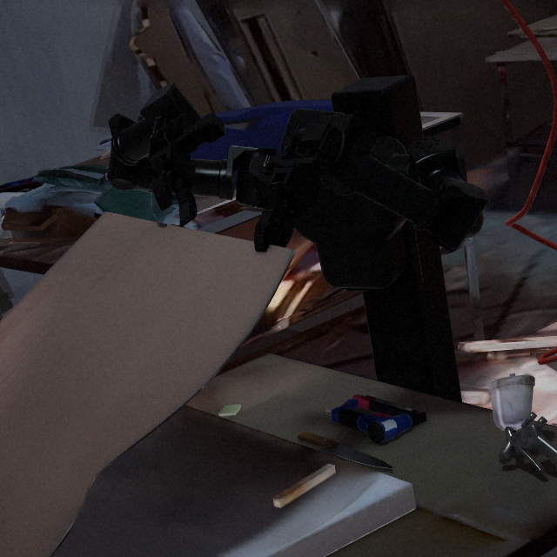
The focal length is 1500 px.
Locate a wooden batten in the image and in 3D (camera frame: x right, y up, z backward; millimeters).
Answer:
(312, 482), at (65, -385, -2826)

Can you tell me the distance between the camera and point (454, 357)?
3.678 m

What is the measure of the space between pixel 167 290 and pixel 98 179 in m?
2.171

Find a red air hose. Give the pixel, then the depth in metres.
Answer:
(546,242), 2.105 metres

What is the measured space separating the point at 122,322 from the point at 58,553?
0.439 m

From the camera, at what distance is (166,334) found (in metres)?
2.684

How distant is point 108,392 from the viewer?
2.647 meters

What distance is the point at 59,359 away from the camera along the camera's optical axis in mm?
2833

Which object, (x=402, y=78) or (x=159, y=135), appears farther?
(x=402, y=78)

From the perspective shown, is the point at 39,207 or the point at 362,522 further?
the point at 39,207

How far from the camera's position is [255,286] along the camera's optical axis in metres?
2.639

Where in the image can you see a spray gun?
(516, 412)

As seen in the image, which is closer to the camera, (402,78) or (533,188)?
(533,188)

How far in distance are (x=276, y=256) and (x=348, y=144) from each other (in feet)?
0.972

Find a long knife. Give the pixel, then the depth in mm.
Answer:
[336,448], 3092 mm

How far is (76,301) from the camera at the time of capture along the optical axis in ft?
9.744

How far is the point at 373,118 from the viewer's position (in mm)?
3398

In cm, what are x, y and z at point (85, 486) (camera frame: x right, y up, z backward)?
(-31.7, -34.3, -246.4)

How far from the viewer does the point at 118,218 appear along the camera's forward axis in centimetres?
314.5

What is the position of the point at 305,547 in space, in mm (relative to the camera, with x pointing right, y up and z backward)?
(47, -474, -2635)

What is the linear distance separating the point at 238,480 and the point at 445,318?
0.911 metres
